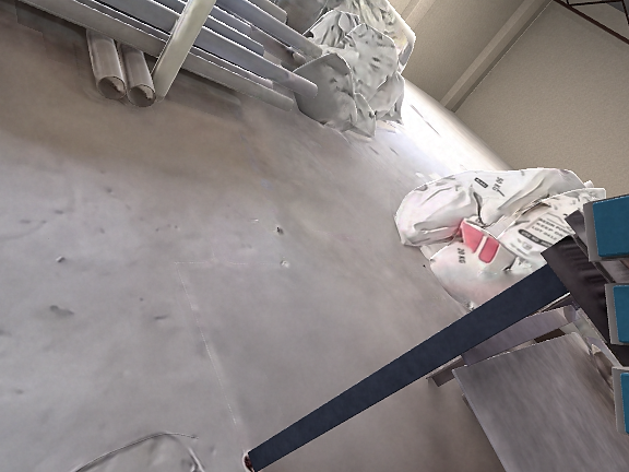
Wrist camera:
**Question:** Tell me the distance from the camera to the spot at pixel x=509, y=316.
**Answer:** About 62.3 centimeters.

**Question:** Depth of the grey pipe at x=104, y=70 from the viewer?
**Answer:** About 171.5 centimeters.

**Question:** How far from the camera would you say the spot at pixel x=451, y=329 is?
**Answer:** About 68.7 centimeters.

